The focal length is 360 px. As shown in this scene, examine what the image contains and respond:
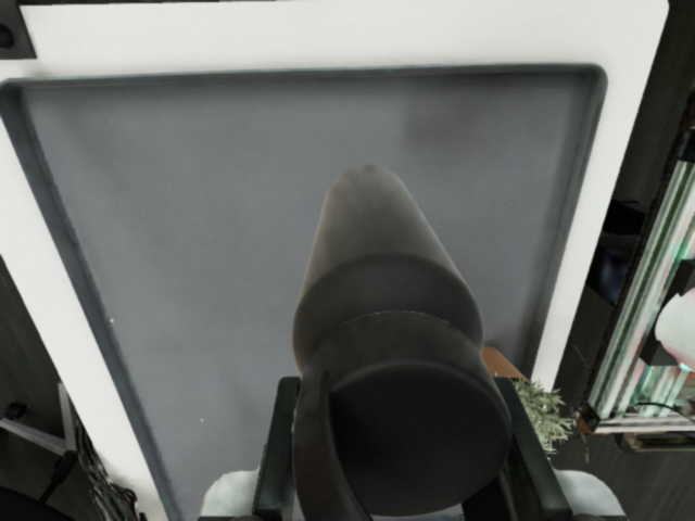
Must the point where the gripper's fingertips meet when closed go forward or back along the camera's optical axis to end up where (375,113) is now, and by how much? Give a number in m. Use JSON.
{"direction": "forward", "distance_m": 0.271}

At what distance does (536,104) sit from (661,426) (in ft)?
2.054

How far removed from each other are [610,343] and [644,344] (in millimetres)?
47

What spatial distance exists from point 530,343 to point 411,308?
0.496 metres

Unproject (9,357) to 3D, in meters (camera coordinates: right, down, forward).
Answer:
(-1.377, 0.396, 1.477)

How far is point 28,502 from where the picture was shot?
45.81 inches

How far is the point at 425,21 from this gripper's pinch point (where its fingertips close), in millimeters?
371

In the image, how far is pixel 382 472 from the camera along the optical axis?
10.0cm

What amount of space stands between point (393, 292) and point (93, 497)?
0.887 m

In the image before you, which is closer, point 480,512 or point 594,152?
point 480,512

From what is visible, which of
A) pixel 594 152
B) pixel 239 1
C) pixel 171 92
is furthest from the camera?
pixel 594 152

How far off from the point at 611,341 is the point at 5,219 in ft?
2.887

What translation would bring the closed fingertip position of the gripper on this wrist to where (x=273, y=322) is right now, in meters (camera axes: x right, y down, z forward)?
(-0.119, 0.046, 0.389)

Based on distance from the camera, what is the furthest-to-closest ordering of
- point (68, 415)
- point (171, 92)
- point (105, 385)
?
point (68, 415) > point (105, 385) > point (171, 92)

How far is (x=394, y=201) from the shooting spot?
0.196 m

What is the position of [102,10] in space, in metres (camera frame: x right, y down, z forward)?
(-0.236, -0.241, 0.349)

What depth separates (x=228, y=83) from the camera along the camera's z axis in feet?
1.235

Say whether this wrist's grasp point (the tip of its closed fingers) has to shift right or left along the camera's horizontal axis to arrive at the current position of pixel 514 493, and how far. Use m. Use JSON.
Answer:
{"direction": "right", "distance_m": 0.029}

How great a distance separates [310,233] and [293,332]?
32.4cm

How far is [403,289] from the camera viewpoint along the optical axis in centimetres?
11.7

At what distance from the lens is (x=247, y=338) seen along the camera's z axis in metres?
0.521

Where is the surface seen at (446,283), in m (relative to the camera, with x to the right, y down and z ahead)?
(0.034, 0.008, 0.123)

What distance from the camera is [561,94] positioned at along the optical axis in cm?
38.9

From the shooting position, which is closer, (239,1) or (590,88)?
(239,1)

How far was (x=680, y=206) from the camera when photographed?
18.39 inches

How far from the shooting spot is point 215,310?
0.499 meters

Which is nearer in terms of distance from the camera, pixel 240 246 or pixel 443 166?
pixel 443 166
